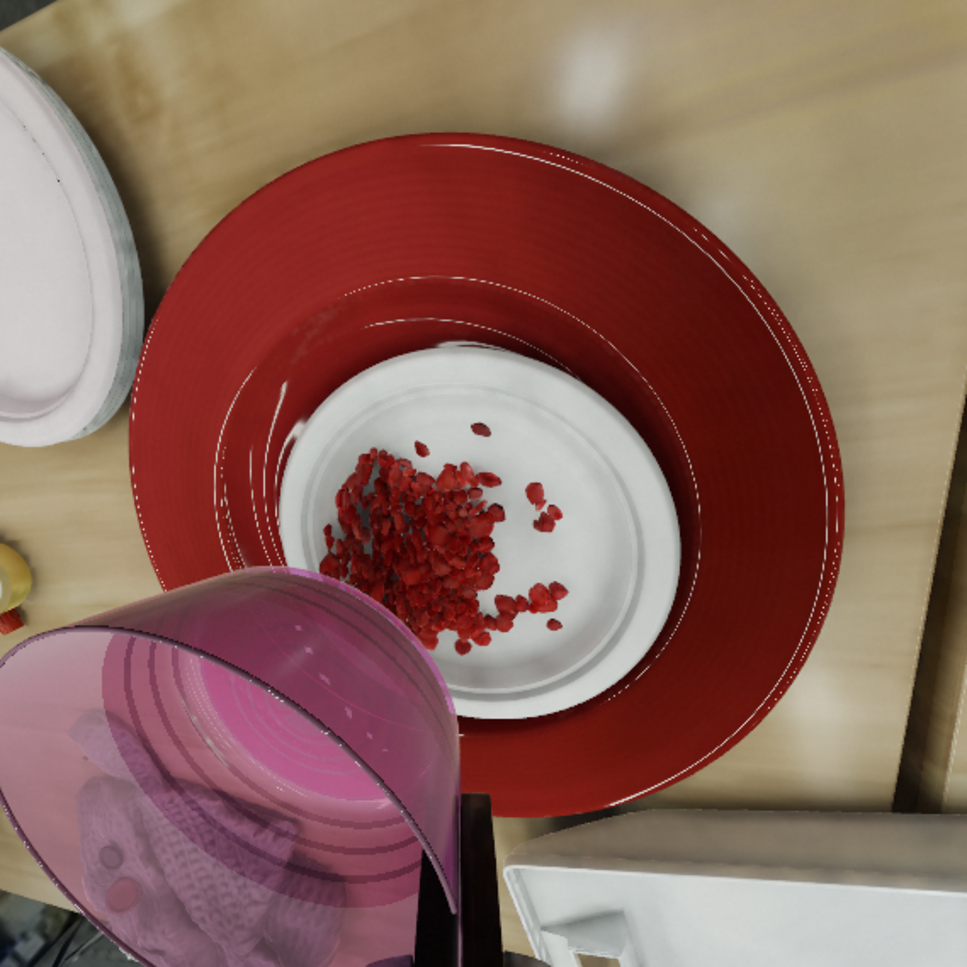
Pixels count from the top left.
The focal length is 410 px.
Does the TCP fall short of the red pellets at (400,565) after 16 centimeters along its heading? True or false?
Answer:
false
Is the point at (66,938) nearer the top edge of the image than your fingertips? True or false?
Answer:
false
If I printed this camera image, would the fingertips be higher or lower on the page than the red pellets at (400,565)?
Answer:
lower
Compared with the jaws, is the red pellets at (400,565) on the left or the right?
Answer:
left
